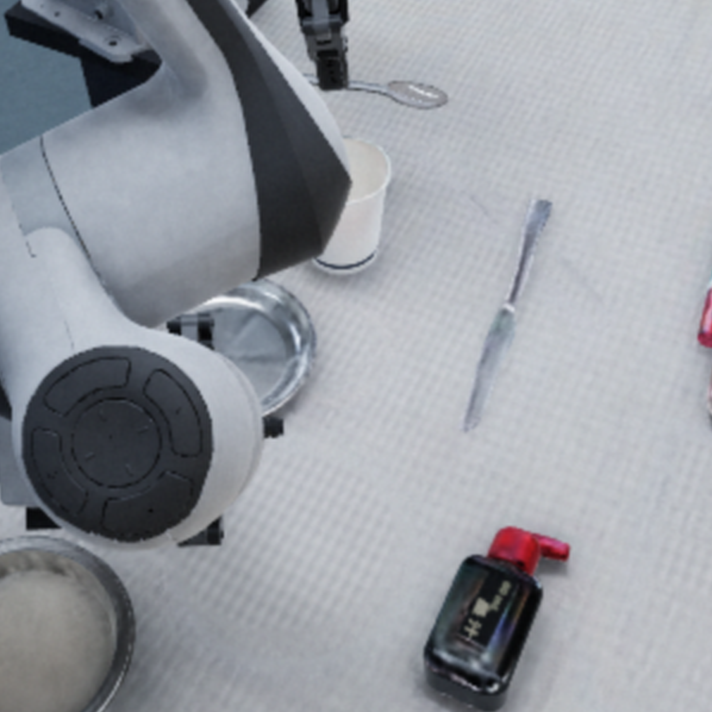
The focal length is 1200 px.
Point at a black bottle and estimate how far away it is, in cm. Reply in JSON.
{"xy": [484, 644], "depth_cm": 65.3}
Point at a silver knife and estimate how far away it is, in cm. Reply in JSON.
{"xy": [534, 210], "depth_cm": 91.7}
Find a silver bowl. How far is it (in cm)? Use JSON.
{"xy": [20, 646], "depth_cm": 69.4}
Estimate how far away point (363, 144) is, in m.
0.882
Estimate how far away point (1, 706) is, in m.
0.670
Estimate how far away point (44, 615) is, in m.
0.706
